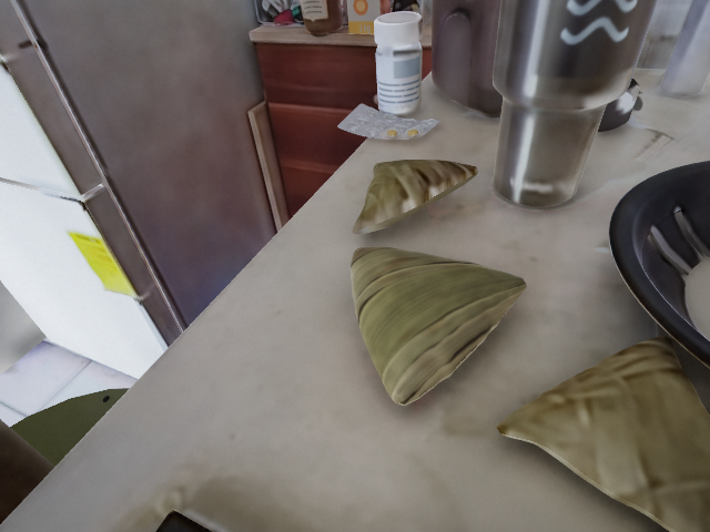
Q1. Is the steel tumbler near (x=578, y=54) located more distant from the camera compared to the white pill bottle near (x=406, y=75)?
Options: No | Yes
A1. No

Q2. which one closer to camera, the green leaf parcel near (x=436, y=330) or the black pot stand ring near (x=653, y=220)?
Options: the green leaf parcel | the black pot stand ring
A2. the green leaf parcel

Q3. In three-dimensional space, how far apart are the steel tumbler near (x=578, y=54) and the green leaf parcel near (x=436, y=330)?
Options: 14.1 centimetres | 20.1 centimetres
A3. 20.1 centimetres

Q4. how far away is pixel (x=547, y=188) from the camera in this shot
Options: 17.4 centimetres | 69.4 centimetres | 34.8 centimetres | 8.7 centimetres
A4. 34.8 centimetres

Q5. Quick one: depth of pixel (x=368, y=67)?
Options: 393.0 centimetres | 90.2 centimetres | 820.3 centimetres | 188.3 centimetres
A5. 90.2 centimetres

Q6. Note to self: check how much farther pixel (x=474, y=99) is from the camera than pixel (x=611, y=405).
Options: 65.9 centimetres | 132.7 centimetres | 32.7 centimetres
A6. 32.7 centimetres

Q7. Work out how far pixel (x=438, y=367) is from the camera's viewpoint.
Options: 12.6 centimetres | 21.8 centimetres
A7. 21.8 centimetres

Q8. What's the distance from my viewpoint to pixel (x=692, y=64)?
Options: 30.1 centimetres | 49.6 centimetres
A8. 49.6 centimetres

